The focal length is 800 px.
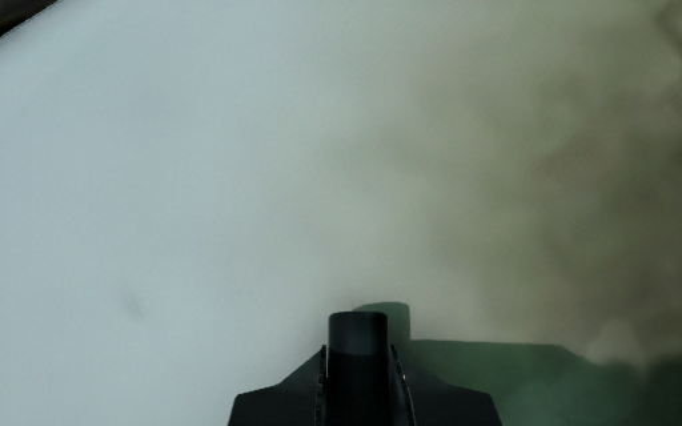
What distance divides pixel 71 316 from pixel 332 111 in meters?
0.06

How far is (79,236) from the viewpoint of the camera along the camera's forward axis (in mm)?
158

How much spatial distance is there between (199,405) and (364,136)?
0.06m

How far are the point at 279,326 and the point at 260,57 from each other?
54 mm

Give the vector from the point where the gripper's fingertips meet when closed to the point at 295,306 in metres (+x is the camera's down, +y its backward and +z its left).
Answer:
(-0.008, -0.006, 0.012)

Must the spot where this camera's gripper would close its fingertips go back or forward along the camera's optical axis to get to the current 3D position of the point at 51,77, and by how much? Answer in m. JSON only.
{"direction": "forward", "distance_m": 0.019}

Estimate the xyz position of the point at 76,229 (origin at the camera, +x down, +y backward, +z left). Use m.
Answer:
(0.003, -0.158, 0.052)

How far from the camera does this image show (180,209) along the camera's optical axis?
0.16 meters

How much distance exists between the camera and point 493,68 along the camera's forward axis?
15.9 centimetres

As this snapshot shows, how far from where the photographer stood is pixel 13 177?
16.1 centimetres

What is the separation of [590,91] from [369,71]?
4.4cm

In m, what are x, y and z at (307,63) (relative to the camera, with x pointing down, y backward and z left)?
(-0.030, -0.162, 0.007)

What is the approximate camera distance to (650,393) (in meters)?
0.14

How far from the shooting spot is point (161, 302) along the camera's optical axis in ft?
0.51

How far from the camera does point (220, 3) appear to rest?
0.17 meters

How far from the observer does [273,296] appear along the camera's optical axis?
153 mm

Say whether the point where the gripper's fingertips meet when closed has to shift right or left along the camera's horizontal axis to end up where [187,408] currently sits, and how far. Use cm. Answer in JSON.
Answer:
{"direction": "left", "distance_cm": 3.2}

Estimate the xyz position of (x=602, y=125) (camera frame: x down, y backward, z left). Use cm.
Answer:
(-1.7, -15.6, -5.1)

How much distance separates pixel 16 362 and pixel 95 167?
0.04 m

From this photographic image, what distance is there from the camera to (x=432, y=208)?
15.4 centimetres

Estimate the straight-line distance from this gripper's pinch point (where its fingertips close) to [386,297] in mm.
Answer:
12

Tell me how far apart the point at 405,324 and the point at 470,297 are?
0.01 meters
